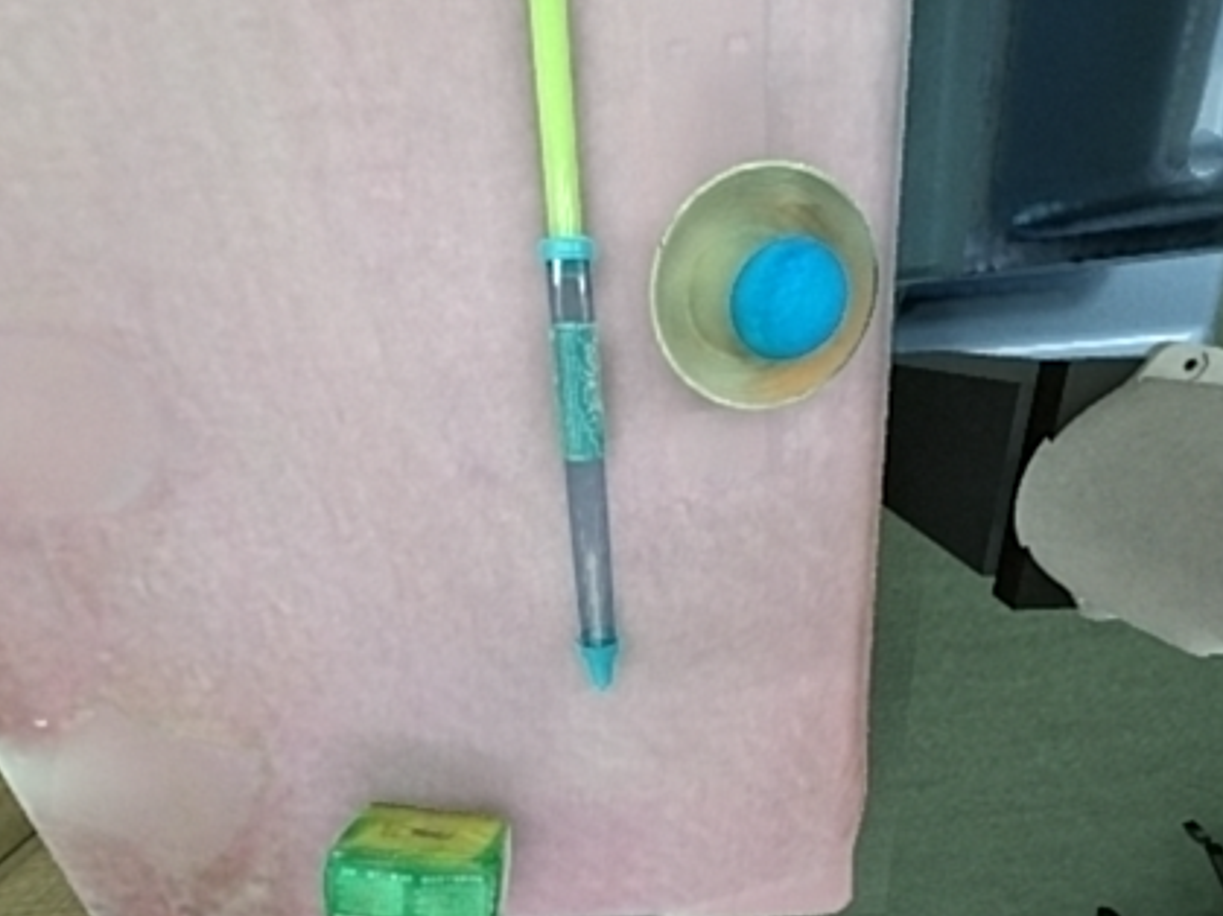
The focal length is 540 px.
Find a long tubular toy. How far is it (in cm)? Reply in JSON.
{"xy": [591, 468], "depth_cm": 33.4}
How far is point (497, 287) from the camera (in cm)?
32.6
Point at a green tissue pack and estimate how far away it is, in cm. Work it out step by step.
Pixel: (456, 888)
Edges: (324, 868), (507, 885)
Span in the image = √((507 − 324)² + (885 − 868)²) = 184 px
Real span ≈ 13.5 cm
Distance = focal length × real span / span in the image = 540 × 13.5 / 184 = 39.6 cm
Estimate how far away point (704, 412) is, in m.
0.353
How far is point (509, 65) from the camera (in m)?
0.289
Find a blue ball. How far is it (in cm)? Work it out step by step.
Pixel: (801, 272)
Edges: (748, 259), (828, 339)
Span in the image = √((828 − 748)² + (339 − 259)²) = 113 px
Real span ≈ 5.9 cm
Distance = focal length × real span / span in the image = 540 × 5.9 / 113 = 28.2 cm
